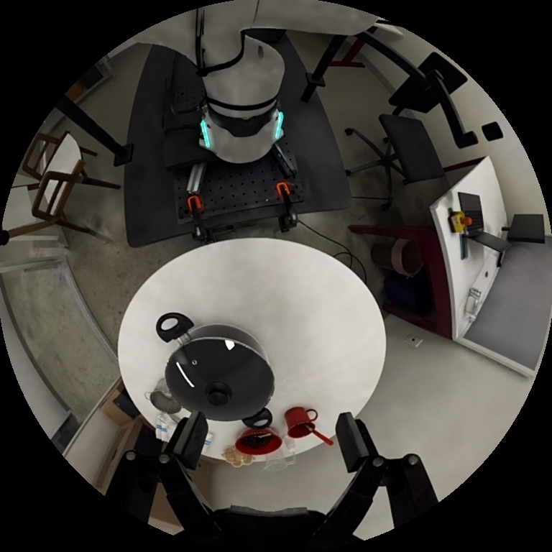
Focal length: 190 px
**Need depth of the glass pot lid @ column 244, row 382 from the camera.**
About 13.7 in.

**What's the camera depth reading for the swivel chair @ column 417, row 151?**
About 30.9 in.

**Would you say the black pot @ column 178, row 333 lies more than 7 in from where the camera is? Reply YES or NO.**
YES.

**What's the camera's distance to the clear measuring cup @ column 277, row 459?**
About 19.1 in.

